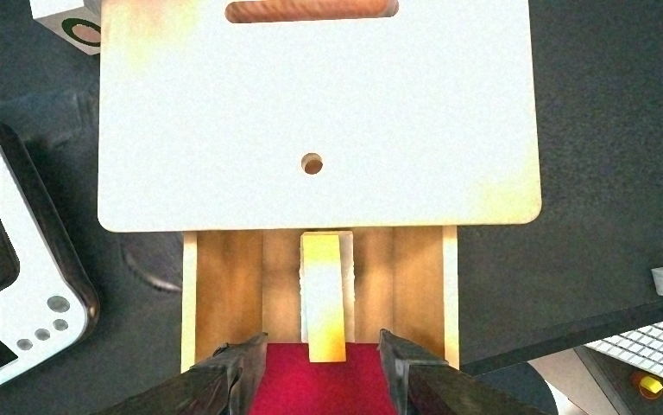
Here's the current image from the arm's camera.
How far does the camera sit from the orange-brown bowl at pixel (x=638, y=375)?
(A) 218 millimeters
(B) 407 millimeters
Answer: (B)
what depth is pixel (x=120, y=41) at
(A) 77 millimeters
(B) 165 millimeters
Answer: (A)
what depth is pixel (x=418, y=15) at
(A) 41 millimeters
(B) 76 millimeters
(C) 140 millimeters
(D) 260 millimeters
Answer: (B)
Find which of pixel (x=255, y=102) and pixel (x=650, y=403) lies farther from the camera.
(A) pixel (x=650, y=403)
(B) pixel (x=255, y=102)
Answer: (A)
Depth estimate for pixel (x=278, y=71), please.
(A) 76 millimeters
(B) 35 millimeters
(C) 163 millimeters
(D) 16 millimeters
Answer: (A)
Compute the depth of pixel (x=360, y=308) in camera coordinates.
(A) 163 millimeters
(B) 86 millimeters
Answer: (A)
